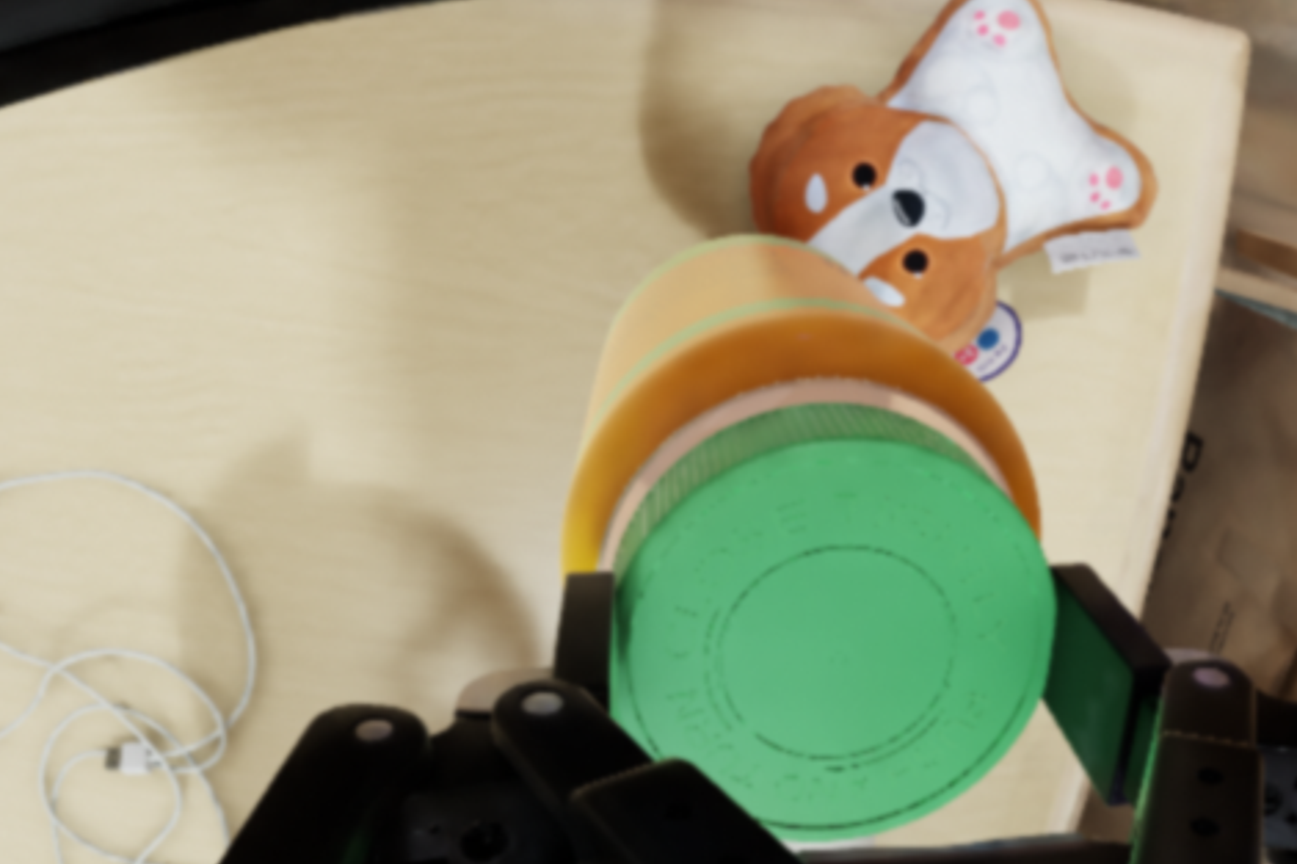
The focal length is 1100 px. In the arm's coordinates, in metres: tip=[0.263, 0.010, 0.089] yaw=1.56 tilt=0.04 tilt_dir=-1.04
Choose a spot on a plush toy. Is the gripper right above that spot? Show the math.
Plush toy: at (978, 109)
Where the gripper would land: (758, 363)
Gap right in the picture ≈ 0.075 m
Gap up in the picture ≈ 0.079 m
Picture right, in the arm's axes = (cos(yaw), sin(yaw)) = (cos(1.56), sin(1.56)) = (0.011, 1.000)
Picture up, in the arm's axes = (-sin(yaw), cos(yaw)) = (-1.000, 0.011)
Move = gap right × picture right + gap up × picture up = 0.075 × (0.011, 1.000) + 0.079 × (-1.000, 0.011) = (-0.078, 0.076) m
Target = tip + move = (0.263, 0.010) + (-0.078, 0.076) = (0.185, 0.086) m
Distance to move = √((-0.078)² + 0.076²) = 0.109 m
Lined up (within 0.02 m)? 0.109 ≥ 0.02, so no
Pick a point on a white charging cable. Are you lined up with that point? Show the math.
White charging cable: at (144, 760)
Where the gripper would land: (758, 363)
Gap right in the picture ≈ -0.284 m
Gap up in the picture ≈ -0.217 m
Picture right, in the arm's axes = (cos(yaw), sin(yaw)) = (cos(1.56), sin(1.56)) = (0.011, 1.000)
Picture up, in the arm's axes = (-sin(yaw), cos(yaw)) = (-1.000, 0.011)
Move = gap right × picture right + gap up × picture up = -0.284 × (0.011, 1.000) + (-0.217) × (-1.000, 0.011) = (0.214, -0.286) m
Target = tip + move = (0.263, 0.010) + (0.214, -0.286) = (0.477, -0.276) m
Distance to move = √(0.214² + (-0.286)²) = 0.357 m
Lined up (within 0.02 m)? 0.357 ≥ 0.02, so no
